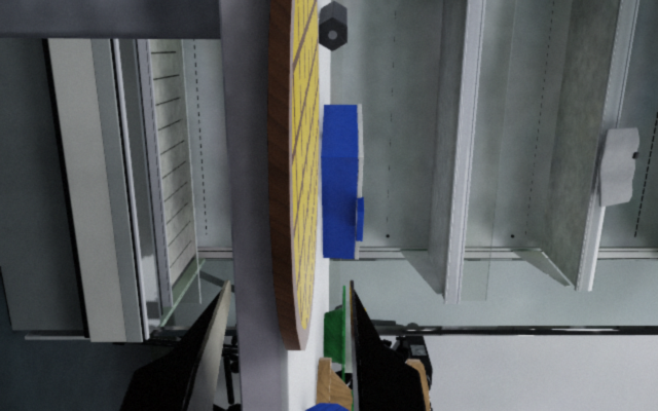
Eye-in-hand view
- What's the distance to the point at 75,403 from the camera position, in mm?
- Looks like 1484 millimeters.
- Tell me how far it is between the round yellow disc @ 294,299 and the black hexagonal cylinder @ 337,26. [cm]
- About 25.1 centimeters, straight-line.
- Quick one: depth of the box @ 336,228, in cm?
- Approximately 47.9 centimeters.
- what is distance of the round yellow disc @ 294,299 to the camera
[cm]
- It's about 14.2 centimeters away.
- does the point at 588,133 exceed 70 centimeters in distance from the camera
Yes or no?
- yes
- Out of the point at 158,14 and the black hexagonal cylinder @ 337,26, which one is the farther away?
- The black hexagonal cylinder @ 337,26 lies farther out.
